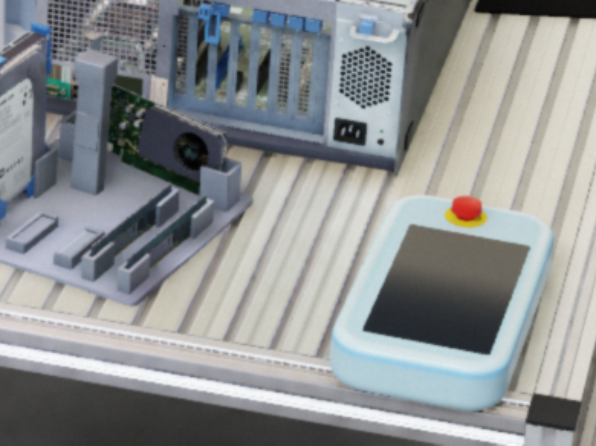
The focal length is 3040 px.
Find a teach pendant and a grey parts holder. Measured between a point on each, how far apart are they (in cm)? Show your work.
Teach pendant: at (419, 275), depth: about 259.4 cm
Grey parts holder: at (100, 182), depth: about 276.8 cm
Gap across the image: about 28.9 cm
Depth gap = 276.8 - 259.4 = 17.4 cm
Straight-line distance = sqrt(gap across the image^2 + depth gap^2) = sqrt(28.9^2 + 17.4^2) = 33.7 cm
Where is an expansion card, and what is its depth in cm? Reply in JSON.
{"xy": [153, 127], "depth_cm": 277.2}
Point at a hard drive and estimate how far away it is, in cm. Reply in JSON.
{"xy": [0, 119], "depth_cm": 267.1}
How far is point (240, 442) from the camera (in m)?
3.33
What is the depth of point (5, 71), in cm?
265.4
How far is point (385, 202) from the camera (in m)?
2.81
